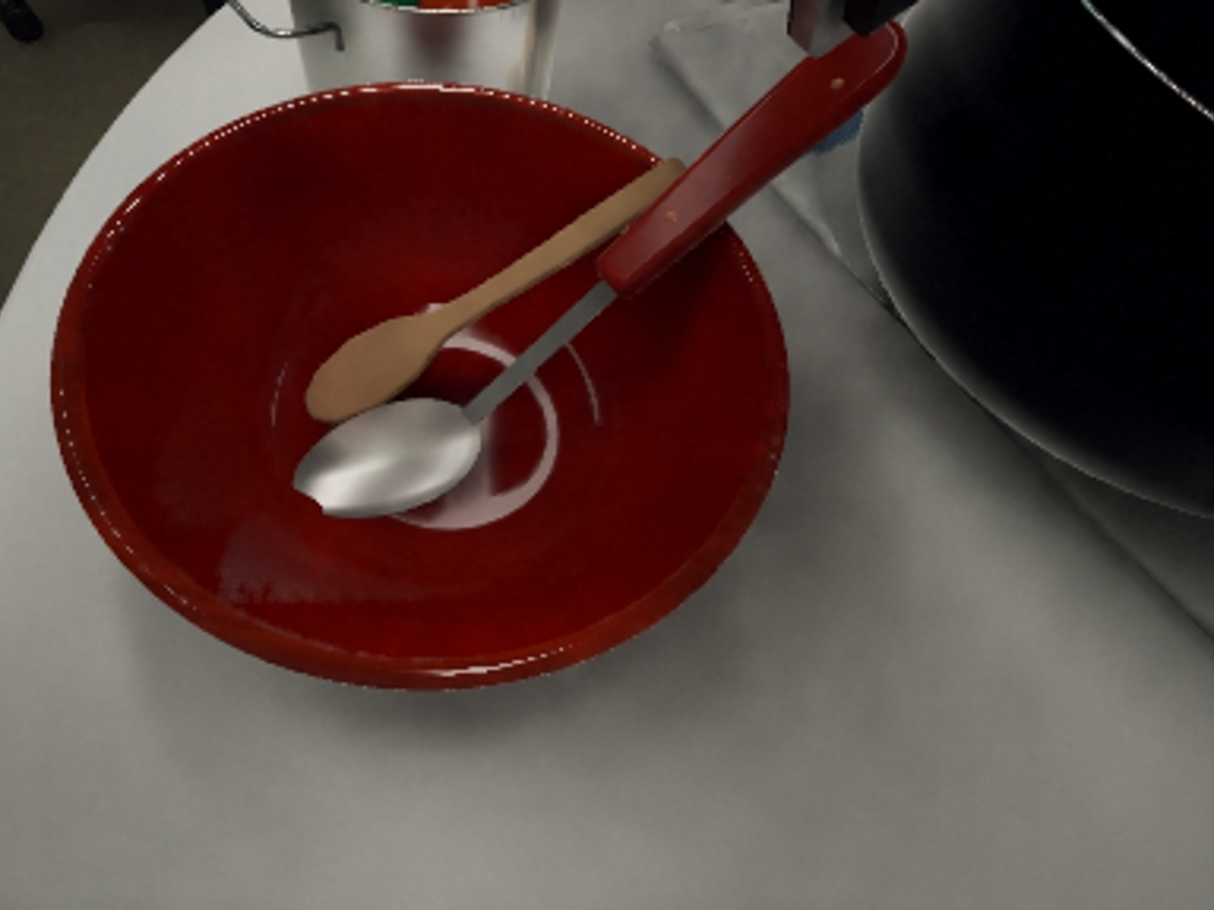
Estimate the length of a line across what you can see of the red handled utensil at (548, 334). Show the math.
Physical size ≈ 18.4 cm
Edges: (322, 513), (906, 52)
Apparent size = √((906 − 322)² + (513 − 52)²) = 744 px
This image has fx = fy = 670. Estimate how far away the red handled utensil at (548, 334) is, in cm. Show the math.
Depth = focal length × physical size ÷ apparent size = 670 × 18.4 ÷ 744 = 16.6 cm
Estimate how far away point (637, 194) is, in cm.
18.0
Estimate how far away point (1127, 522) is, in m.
0.212
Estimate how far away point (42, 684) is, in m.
0.159
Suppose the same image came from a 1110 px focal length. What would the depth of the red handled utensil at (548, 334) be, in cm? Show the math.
Depth = focal length × physical size ÷ apparent size = 1110 × 18.4 ÷ 744 = 27.5 cm
